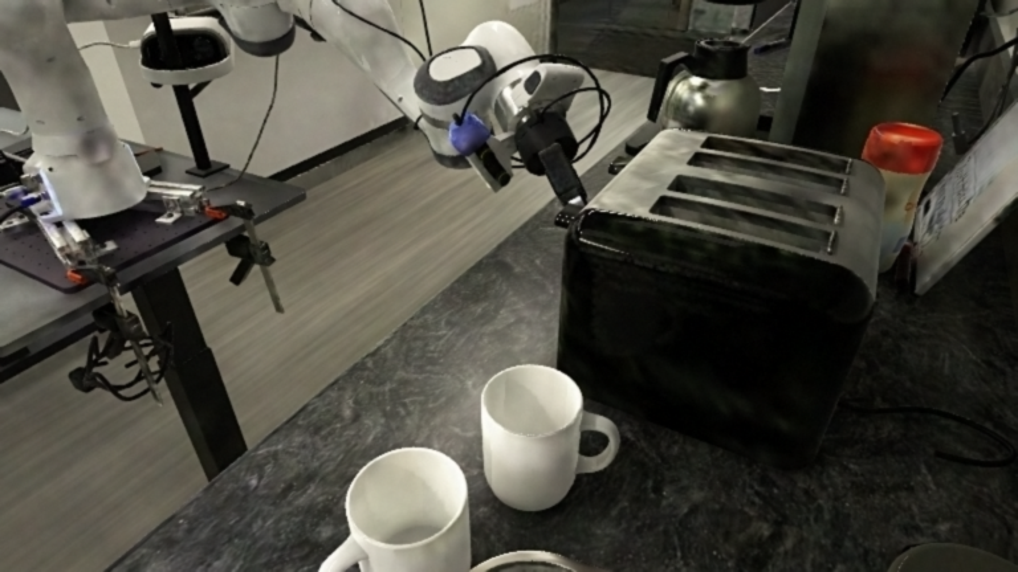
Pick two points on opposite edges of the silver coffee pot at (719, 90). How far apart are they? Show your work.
True size ≈ 18.1 cm
Opposite edges: (654, 83), (760, 89)
Size in pixels = sqrt((760 - 654)^2 + (89 - 83)^2) = 106 px
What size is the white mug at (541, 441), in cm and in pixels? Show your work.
True size ≈ 10.4 cm
Opposite edges: (493, 377), (572, 483)
Size in pixels = sqrt((572 - 493)^2 + (483 - 377)^2) = 132 px
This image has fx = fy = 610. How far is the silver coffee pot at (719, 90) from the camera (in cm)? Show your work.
Depth = focal length * true size / size in pixels = 610 * 18.1 / 106 = 104.2 cm
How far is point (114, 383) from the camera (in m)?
1.873
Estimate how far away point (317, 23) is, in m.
0.909
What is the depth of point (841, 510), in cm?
48.4
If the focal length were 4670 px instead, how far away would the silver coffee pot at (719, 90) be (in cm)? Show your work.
Depth = focal length * true size / size in pixels = 4670 * 18.1 / 106 = 797.4 cm
